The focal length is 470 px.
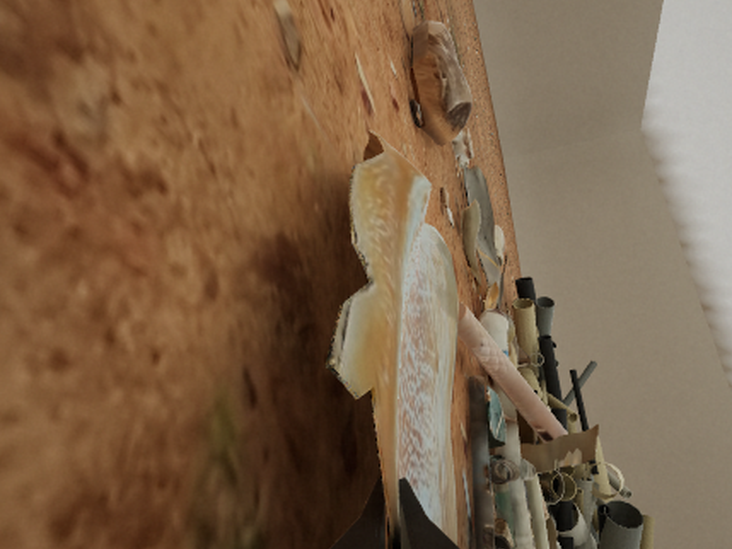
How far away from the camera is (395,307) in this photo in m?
0.175

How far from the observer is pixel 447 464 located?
32.3 cm

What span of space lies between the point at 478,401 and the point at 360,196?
0.460m

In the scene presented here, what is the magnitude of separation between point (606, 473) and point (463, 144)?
127.2 centimetres

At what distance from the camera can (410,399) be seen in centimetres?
27.0

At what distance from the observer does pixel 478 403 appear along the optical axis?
1.892 ft

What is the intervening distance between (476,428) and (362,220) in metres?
0.454

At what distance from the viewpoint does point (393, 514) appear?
0.132 metres

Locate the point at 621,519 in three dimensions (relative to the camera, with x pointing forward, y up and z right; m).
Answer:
(1.182, -0.633, 0.662)

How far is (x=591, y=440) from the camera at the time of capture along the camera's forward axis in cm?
51.9

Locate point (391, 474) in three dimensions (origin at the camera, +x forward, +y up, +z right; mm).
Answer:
(139, -60, 8)

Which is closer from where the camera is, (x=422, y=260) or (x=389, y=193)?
(x=389, y=193)

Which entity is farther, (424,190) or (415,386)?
(415,386)

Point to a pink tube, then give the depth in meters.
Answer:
[492, 358], 0.569 meters

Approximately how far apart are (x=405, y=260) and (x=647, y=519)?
4.645 feet

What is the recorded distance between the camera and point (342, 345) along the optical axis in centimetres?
12.4

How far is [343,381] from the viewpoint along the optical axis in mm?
120

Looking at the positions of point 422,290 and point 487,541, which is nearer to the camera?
point 422,290
